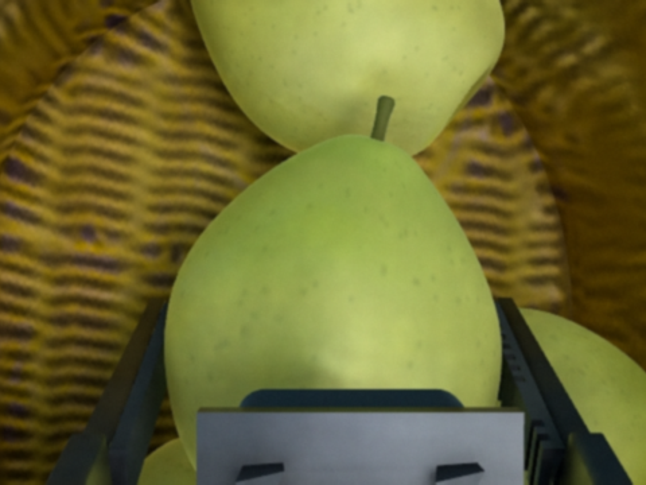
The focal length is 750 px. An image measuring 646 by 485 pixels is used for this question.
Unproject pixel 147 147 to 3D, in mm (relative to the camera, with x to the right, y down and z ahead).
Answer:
(-56, -30, 240)

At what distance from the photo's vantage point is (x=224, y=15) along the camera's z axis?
190mm

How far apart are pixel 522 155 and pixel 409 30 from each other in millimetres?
99

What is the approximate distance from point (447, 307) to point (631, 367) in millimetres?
87

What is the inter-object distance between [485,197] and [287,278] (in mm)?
140

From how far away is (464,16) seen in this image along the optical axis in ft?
0.603

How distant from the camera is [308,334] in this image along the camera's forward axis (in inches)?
5.19

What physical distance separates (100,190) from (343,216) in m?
0.124

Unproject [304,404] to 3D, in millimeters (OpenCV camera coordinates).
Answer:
(-2, 15, 72)

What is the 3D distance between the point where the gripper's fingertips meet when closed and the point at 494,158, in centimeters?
10.8

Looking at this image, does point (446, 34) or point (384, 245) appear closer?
point (384, 245)

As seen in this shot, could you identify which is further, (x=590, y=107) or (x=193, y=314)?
(x=590, y=107)

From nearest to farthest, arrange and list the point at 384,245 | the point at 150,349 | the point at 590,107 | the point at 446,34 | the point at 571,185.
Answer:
the point at 384,245 → the point at 150,349 → the point at 446,34 → the point at 590,107 → the point at 571,185

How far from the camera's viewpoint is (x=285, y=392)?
0.077m

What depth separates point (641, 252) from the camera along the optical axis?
0.232 metres

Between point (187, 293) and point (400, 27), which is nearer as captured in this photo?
point (187, 293)

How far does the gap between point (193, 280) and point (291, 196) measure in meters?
0.026

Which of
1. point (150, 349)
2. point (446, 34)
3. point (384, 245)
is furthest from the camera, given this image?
point (446, 34)

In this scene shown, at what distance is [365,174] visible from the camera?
144mm

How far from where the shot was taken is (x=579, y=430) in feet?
0.445

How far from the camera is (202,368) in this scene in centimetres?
14.1

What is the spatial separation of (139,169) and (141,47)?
3.9 centimetres

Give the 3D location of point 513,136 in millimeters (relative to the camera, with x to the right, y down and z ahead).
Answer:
(66, -37, 262)

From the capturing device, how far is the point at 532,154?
263 millimetres

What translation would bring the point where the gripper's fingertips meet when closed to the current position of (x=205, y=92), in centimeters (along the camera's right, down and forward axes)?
(-4.0, -6.8, 6.1)

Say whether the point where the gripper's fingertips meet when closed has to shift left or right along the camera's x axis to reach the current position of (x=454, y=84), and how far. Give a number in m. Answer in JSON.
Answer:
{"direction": "right", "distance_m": 0.031}

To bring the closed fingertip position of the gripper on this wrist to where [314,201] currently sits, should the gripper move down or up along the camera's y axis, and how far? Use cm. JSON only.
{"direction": "up", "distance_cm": 2.7}
